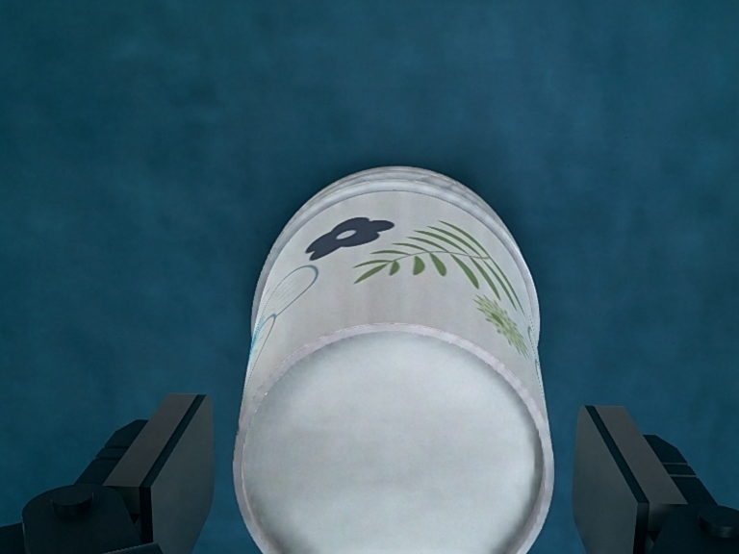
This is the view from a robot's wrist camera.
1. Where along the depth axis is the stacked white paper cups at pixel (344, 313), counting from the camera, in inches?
5.6 inches
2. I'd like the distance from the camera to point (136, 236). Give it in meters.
0.239 meters
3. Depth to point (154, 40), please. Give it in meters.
0.226 meters
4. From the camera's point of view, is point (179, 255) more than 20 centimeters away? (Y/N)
Y
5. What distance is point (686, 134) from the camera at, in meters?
0.228 meters
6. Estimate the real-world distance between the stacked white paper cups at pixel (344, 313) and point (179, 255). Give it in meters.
0.109 meters
